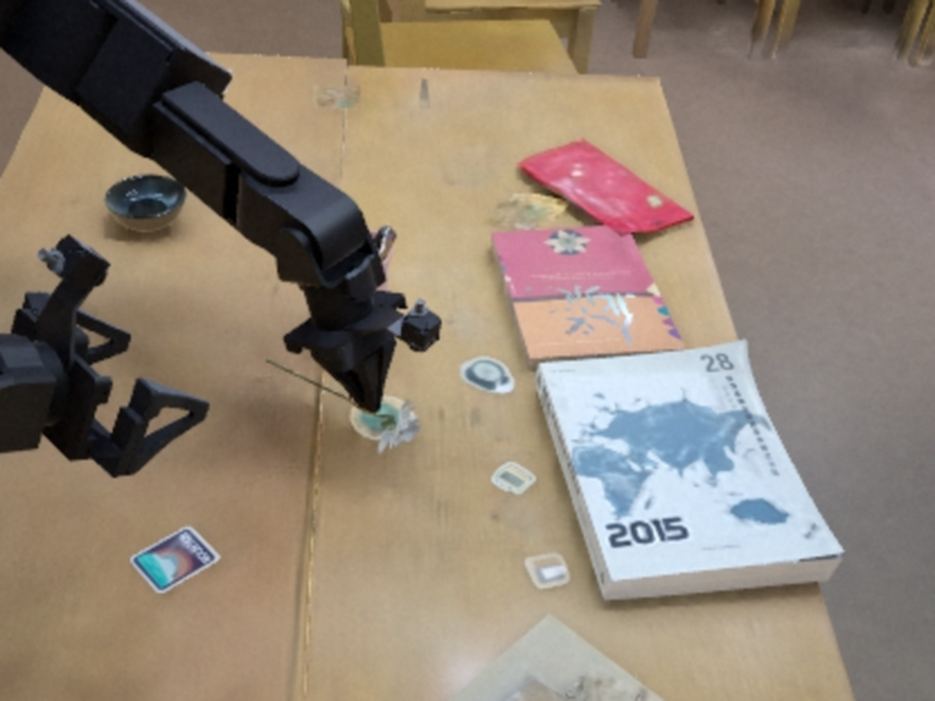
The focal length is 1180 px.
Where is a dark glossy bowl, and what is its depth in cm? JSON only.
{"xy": [134, 210], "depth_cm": 135.8}
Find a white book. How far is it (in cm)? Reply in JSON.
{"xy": [699, 463], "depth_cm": 107.4}
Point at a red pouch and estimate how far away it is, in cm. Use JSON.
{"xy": [595, 176], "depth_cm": 148.0}
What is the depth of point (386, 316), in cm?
102.6
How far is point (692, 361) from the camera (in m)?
1.174
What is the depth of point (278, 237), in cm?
99.2
